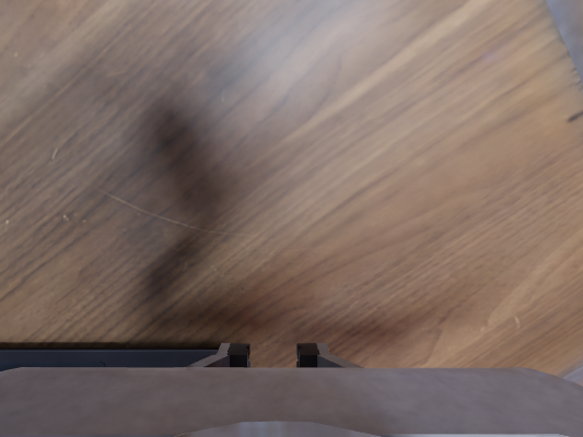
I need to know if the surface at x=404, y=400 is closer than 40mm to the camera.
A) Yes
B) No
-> B
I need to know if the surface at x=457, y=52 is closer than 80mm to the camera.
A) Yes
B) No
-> B
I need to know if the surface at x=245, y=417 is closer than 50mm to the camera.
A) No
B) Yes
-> A
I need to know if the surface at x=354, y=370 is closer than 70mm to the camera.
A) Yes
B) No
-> B
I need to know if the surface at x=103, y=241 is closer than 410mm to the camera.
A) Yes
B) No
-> A
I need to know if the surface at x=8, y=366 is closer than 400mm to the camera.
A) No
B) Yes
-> B
